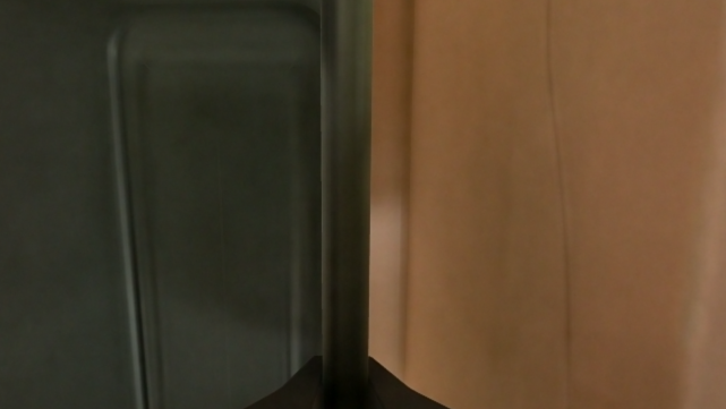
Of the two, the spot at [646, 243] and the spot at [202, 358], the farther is the spot at [202, 358].
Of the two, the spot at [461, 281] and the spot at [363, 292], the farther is the spot at [461, 281].
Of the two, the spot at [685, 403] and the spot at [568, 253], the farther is the spot at [568, 253].
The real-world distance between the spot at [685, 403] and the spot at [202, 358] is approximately 152 millimeters.
